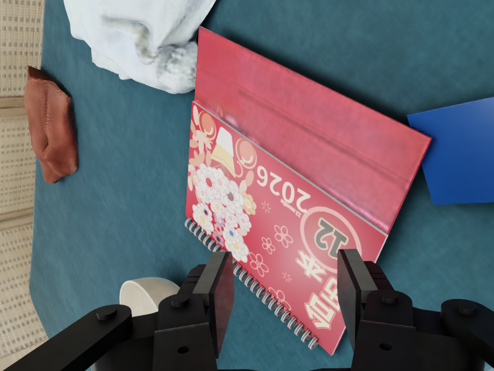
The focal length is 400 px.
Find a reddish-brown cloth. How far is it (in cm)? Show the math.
Location: (61, 159)
Edge pixels: (44, 73), (58, 181)
Apparent size = √((58 - 44)² + (181 - 73)²) = 109 px
True size ≈ 18.3 cm
Distance = focal length · true size / apparent size = 400 · 18.3 / 109 = 67.2 cm
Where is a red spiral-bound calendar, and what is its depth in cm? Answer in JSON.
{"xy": [257, 133], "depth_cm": 32.4}
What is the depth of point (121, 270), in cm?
64.1
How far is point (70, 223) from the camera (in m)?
0.76
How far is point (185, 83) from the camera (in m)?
0.38
